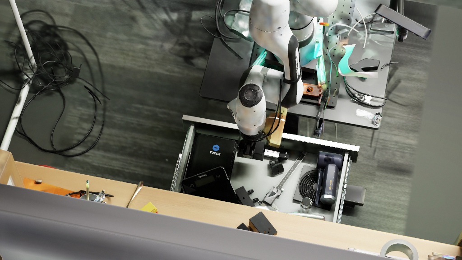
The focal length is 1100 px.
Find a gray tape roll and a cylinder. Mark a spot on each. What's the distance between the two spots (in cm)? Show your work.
Gray tape roll: at (409, 248), depth ≈ 311.0 cm
Cylinder: at (304, 203), depth ≈ 340.5 cm
Gap across the image ≈ 29.8 cm
Depth gap = 340.5 - 311.0 = 29.5 cm
Distance = sqrt(gap across the image^2 + depth gap^2) = sqrt(29.8^2 + 29.5^2) = 41.9 cm
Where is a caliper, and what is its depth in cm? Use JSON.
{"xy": [269, 201], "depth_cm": 346.3}
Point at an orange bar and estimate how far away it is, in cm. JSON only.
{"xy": [317, 92], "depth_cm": 359.4}
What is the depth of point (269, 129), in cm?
329.5
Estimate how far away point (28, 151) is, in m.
4.46
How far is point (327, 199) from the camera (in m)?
3.43
